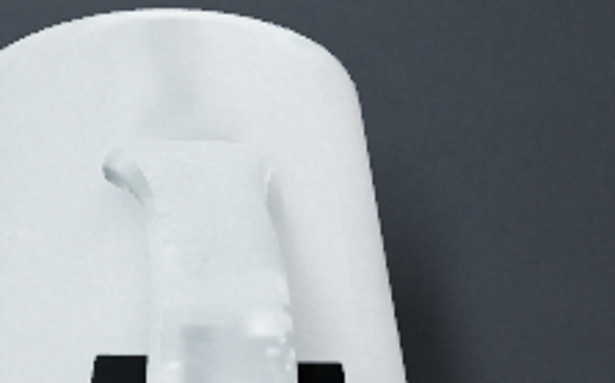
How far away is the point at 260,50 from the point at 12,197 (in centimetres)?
4.4

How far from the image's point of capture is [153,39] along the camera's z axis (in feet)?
0.684

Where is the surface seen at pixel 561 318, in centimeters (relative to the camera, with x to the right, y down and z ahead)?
(5.4, 2.7, 29.7)

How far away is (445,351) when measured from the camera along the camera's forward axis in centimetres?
29.4

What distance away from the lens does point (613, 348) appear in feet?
0.971

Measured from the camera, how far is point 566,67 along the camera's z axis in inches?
12.25

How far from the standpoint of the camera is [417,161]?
0.304 m

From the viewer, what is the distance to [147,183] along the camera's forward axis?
0.599 feet

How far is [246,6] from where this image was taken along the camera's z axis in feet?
1.022

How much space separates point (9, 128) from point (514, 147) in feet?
0.436

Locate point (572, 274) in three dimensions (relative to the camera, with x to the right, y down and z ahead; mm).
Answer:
(56, 18, 300)

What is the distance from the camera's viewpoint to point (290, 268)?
0.198 metres

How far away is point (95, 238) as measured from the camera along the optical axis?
0.194m

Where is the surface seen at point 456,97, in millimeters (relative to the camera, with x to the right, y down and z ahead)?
(33, -21, 308)
